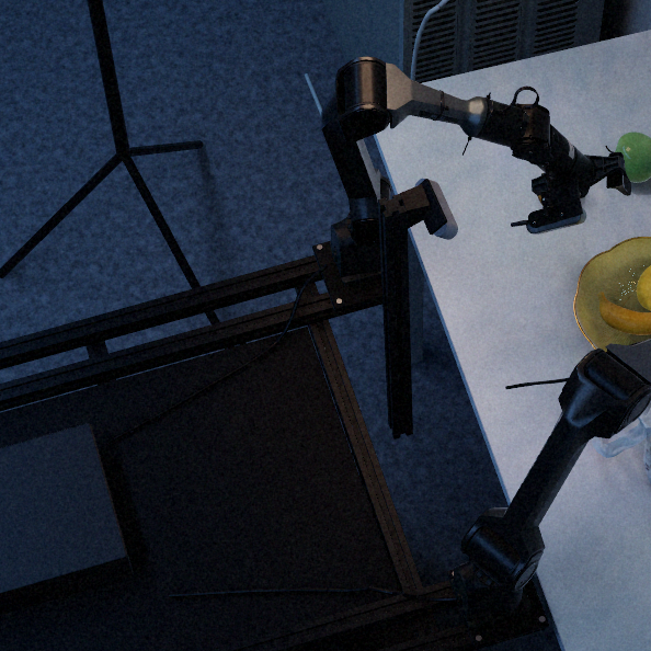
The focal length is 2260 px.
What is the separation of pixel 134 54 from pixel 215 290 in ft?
4.283

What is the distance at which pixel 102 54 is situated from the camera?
3.853m

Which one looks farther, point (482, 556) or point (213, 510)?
point (213, 510)

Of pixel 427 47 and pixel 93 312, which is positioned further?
pixel 93 312

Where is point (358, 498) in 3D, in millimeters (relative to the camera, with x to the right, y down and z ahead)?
(49, 254, 3323)

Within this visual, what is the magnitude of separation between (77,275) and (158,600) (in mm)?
1280

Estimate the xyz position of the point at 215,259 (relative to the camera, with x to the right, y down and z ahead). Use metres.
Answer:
(-0.216, -0.130, 4.417)

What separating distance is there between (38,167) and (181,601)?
152.3 cm

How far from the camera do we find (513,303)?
346.9 cm

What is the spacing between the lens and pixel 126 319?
136.78 inches

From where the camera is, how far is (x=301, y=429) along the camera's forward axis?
11.114 feet

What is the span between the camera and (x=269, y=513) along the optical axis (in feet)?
10.881

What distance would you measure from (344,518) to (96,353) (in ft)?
1.592

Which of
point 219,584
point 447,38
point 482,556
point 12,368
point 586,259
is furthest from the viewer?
point 12,368

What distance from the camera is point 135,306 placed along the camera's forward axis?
3486 millimetres

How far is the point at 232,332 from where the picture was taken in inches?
135.95

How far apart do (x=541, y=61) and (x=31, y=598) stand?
1.226m

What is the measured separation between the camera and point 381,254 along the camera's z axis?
298.3 cm

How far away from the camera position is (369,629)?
321.0 cm

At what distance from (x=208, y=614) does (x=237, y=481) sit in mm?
216

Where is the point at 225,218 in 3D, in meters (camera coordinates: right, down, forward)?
(-0.198, -0.211, 4.465)

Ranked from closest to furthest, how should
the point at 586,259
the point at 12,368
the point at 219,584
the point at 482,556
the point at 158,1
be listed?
the point at 482,556 → the point at 219,584 → the point at 586,259 → the point at 12,368 → the point at 158,1

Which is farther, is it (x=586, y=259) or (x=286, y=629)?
(x=586, y=259)
